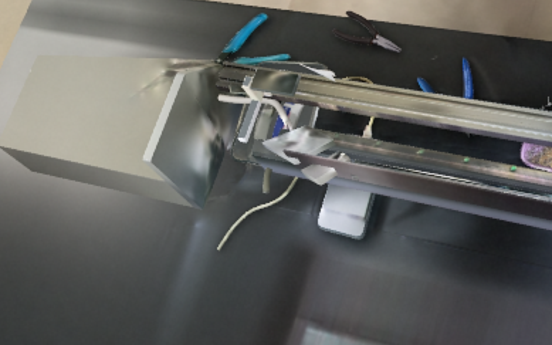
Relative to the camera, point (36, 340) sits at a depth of 1.63 m.
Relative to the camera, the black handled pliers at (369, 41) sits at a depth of 1.62 m.
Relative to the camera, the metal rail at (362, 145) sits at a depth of 1.40 m.
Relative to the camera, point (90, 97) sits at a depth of 1.64 m.
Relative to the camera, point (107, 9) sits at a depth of 1.85 m.
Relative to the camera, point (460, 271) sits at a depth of 1.44 m.
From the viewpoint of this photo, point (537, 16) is 2.54 m away.
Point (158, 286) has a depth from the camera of 1.59 m.
